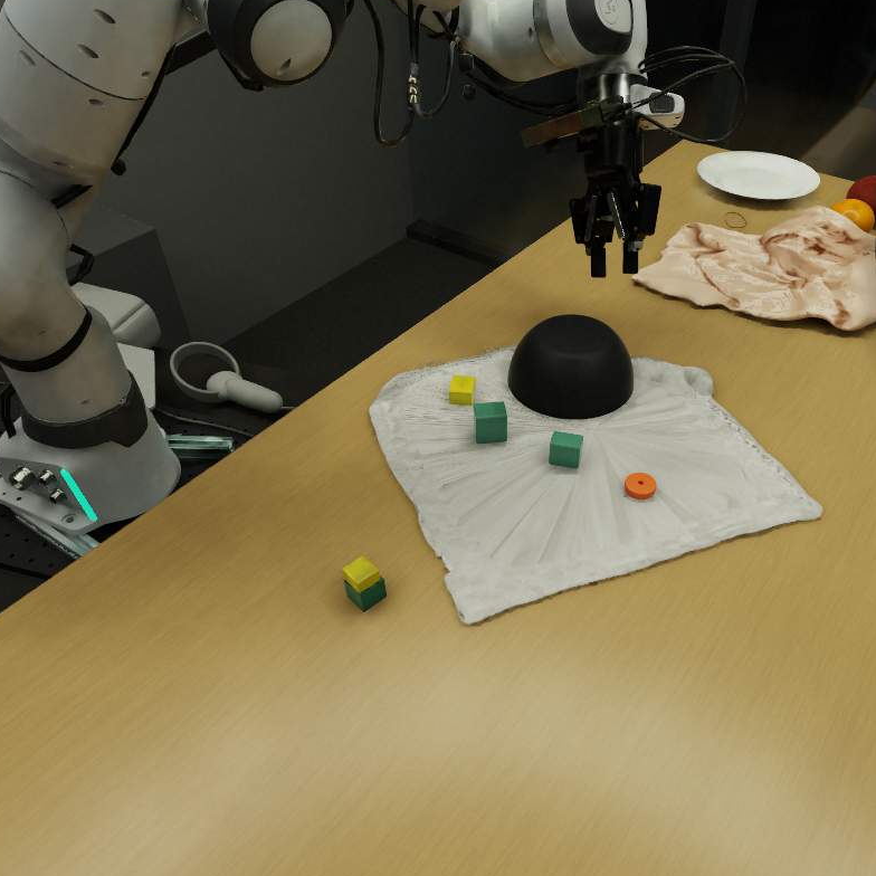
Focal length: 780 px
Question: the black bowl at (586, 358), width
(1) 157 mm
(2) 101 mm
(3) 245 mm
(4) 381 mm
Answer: (1) 157 mm

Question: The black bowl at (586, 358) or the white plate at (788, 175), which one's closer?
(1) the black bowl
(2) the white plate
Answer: (1) the black bowl

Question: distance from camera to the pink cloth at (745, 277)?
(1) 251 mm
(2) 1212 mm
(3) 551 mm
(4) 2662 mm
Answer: (2) 1212 mm

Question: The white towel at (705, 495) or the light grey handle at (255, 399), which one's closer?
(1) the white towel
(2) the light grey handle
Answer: (1) the white towel

